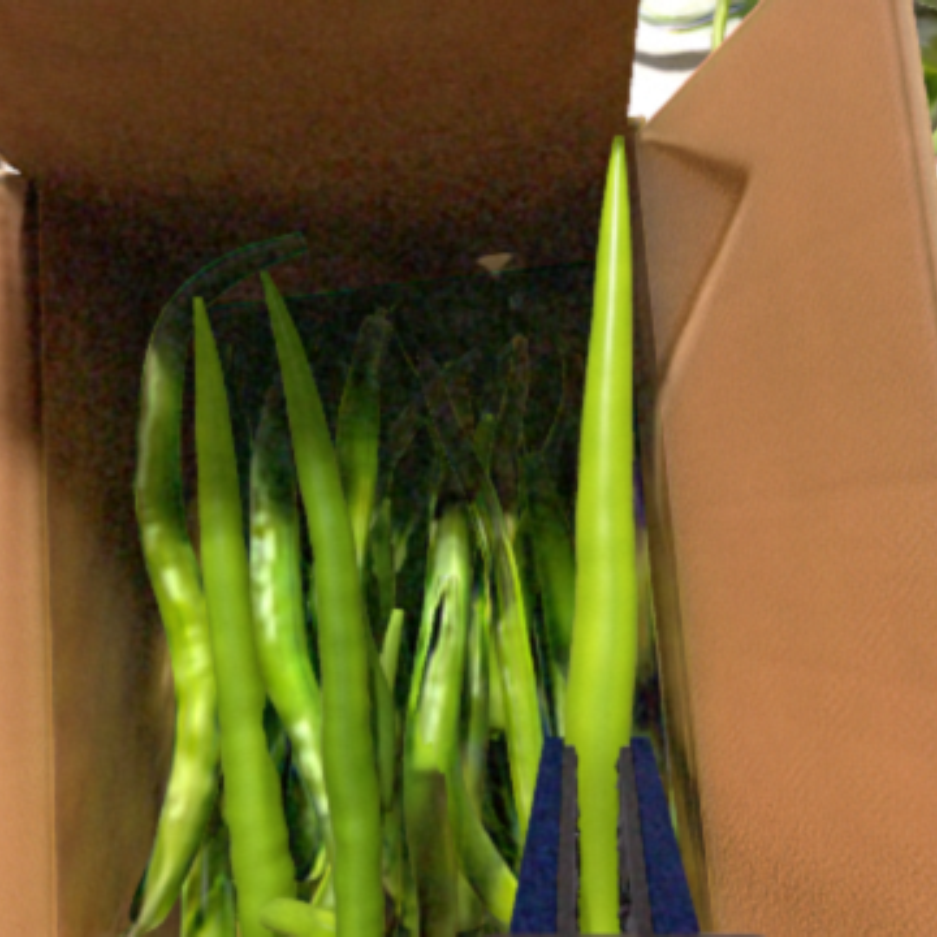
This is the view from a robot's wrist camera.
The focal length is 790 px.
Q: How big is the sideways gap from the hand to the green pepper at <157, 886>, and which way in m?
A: About 0.124 meters to the left.
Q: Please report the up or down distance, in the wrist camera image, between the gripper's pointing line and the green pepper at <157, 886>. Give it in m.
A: 0.071 meters down relative to the gripper axis.
